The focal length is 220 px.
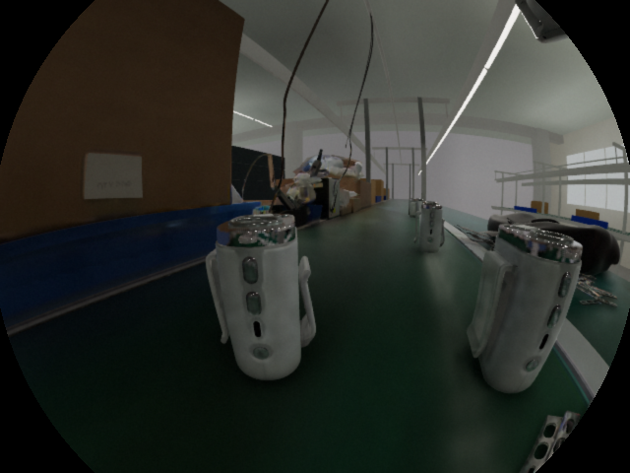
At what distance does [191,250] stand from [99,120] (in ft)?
0.723

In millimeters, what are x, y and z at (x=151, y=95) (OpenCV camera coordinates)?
(-164, -141, 148)

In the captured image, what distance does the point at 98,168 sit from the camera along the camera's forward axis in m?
0.118

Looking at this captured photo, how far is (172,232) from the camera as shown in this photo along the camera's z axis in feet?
0.838

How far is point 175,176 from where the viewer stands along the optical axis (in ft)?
0.651

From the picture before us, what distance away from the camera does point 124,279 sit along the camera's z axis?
19.2cm

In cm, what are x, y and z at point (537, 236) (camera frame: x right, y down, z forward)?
(9.8, 0.0, 6.3)

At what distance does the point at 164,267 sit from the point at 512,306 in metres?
0.344

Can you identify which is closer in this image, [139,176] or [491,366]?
[491,366]

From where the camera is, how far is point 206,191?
241 mm

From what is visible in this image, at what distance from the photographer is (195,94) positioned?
19.7 centimetres

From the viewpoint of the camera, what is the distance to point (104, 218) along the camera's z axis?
131 millimetres

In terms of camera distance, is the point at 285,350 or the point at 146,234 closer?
the point at 285,350

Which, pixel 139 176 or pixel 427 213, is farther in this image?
pixel 427 213

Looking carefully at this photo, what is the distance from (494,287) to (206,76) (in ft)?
1.107

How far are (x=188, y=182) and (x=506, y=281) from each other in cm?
28.5

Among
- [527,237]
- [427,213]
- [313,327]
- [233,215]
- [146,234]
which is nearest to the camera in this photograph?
[527,237]

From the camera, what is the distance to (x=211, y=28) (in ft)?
0.591

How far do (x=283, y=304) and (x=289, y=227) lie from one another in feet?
0.111

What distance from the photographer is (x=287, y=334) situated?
97 mm

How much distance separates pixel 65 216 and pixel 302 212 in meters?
0.544

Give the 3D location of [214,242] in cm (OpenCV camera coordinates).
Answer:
(-16.3, 1.0, 33.5)

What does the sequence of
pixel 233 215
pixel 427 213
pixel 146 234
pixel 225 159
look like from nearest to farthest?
1. pixel 146 234
2. pixel 225 159
3. pixel 427 213
4. pixel 233 215
